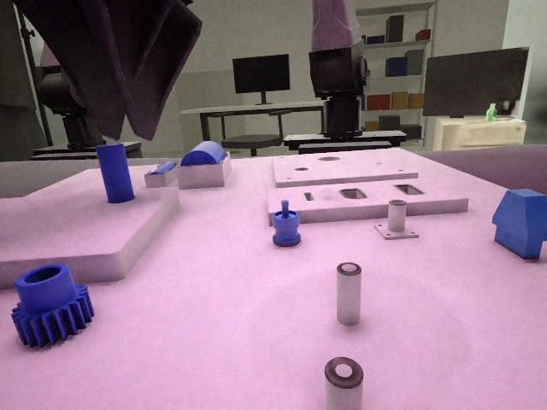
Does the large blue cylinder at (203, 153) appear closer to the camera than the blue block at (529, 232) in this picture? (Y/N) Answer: N.
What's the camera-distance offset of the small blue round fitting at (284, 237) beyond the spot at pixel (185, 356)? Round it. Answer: 6 cm.
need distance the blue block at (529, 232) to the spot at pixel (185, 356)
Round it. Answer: 14 cm.
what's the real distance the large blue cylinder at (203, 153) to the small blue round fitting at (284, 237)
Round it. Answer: 14 cm.
